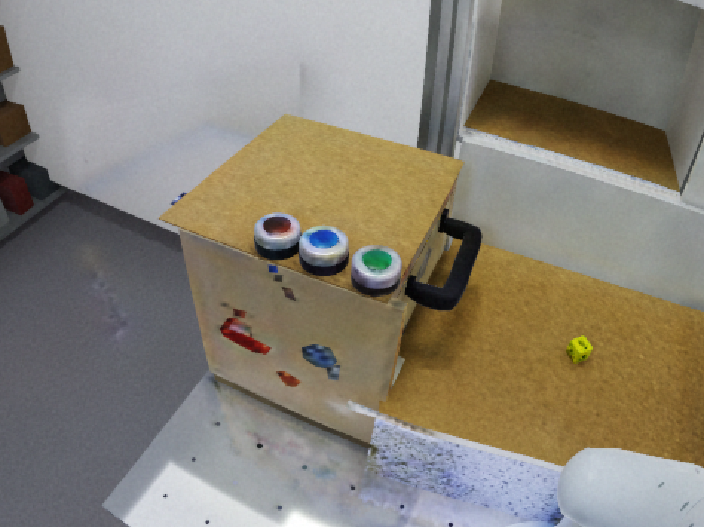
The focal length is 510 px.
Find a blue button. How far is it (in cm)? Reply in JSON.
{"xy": [317, 256], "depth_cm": 69.7}
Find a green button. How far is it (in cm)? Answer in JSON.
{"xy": [388, 278], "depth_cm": 66.4}
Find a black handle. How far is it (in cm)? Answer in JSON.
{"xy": [421, 288], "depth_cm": 76.6}
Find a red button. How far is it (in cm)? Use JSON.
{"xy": [287, 241], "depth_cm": 72.9}
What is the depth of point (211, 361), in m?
1.010
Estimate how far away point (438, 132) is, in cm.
97.9
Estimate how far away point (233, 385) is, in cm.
102.5
